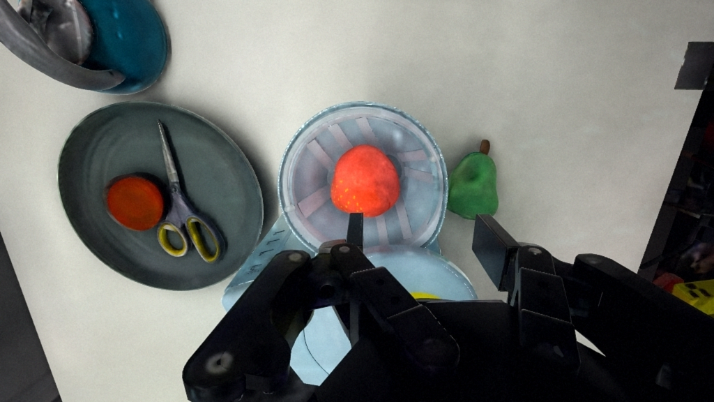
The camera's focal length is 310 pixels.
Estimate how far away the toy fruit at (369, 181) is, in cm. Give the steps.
Physical size ≈ 4.7 cm
Opposite edges: (334, 173), (399, 188)
Size in pixels = √((399 - 334)² + (188 - 173)²) = 67 px
Distance from the camera = focal length · physical size / size in pixels = 310 · 4.7 / 67 = 21.7 cm
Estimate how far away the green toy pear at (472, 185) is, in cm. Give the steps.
Physical size ≈ 7.8 cm
Opposite edges: (472, 153), (472, 219)
Size in pixels = 219 - 153 = 66 px
Distance from the camera = focal length · physical size / size in pixels = 310 · 7.8 / 66 = 36.6 cm
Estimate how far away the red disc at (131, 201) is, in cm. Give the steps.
Physical size ≈ 8.0 cm
Opposite edges: (103, 202), (167, 200)
Size in pixels = √((167 - 103)² + (202 - 200)²) = 64 px
Distance from the camera = focal length · physical size / size in pixels = 310 · 8.0 / 64 = 38.8 cm
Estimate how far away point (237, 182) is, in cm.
41.1
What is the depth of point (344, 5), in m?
0.346
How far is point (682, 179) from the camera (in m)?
1.158
